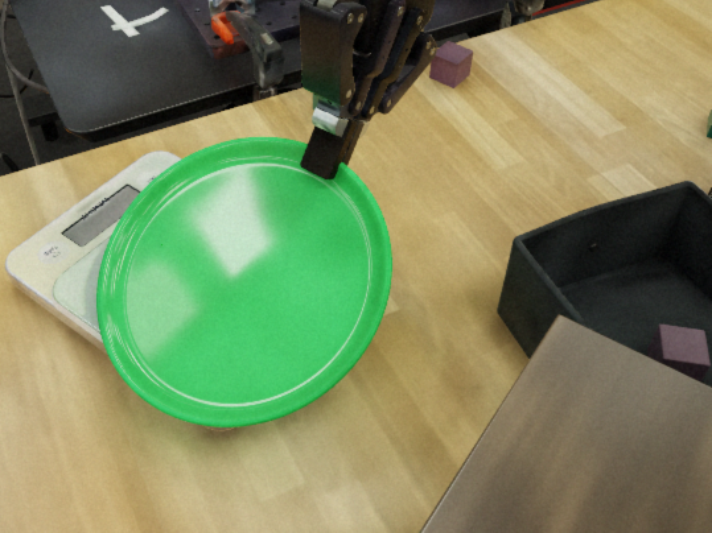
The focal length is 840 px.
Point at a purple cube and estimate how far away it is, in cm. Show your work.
Pixel: (455, 66)
Opposite edges: (443, 84), (460, 45)
Size in the image = sqrt((460 - 443)^2 + (84 - 45)^2) = 43 px
Actual size ≈ 3.5 cm
Distance = focal length * actual size / size in the image = 840 * 3.5 / 43 = 68.4 cm
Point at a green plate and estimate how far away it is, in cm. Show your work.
Pixel: (233, 290)
Opposite edges: (134, 392), (354, 172)
Size in the image = sqrt((354 - 134)^2 + (392 - 172)^2) = 311 px
Actual size ≈ 17.5 cm
Distance = focal length * actual size / size in the image = 840 * 17.5 / 311 = 47.3 cm
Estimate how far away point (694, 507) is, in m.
0.29
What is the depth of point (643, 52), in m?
0.74
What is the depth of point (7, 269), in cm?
54.6
